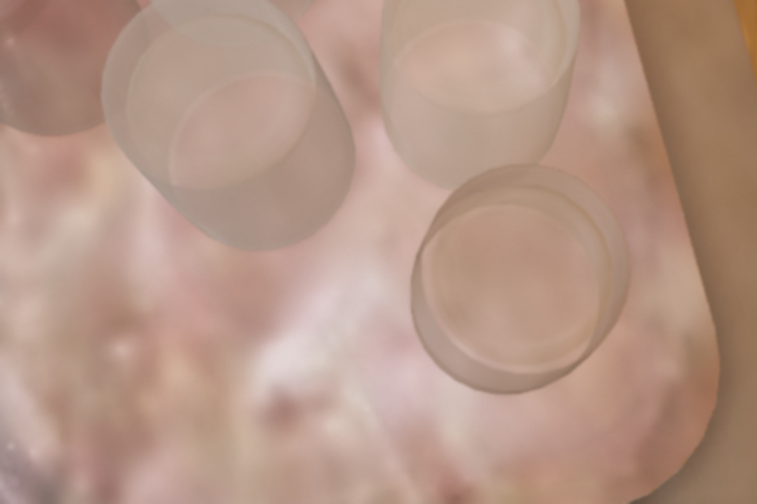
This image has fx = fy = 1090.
[request] How wide do my fingers need to spread to hold the drinking glass near x=512, y=242?
(A) 4.9 centimetres
(B) 8.0 centimetres
(C) 13.1 centimetres
(D) 21.3 centimetres
[reply] A
[request] The drinking glass near x=512, y=242 — depth?
(A) 18.1 centimetres
(B) 26.3 centimetres
(C) 12.4 centimetres
[reply] B
